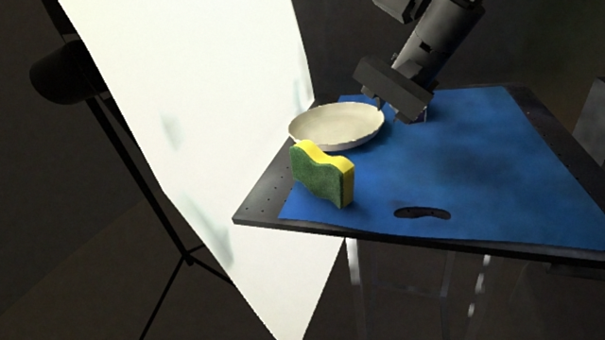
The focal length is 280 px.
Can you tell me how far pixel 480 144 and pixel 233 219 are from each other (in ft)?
1.394

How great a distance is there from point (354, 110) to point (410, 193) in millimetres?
298

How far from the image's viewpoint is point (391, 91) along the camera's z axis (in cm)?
31.5

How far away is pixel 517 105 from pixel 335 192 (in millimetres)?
453

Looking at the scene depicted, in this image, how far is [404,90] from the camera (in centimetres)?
30.6

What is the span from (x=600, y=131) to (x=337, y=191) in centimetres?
63.1

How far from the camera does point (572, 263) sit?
287mm

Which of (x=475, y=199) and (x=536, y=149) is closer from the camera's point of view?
(x=475, y=199)

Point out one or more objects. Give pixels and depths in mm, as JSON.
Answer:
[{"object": "white plate", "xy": [363, 124], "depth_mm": 597}]

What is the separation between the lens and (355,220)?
14.67 inches

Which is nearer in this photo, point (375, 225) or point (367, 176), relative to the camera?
point (375, 225)

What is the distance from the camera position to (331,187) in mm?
381

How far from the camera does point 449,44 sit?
1.062 ft

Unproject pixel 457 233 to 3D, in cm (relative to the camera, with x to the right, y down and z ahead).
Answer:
(18.2, 7.5, 32.8)

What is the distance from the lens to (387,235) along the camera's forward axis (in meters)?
0.346

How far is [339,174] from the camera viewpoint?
1.164ft

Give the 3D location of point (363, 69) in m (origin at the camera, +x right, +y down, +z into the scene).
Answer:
(0.071, -0.116, 0.322)

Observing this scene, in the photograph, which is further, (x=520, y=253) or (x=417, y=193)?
(x=417, y=193)
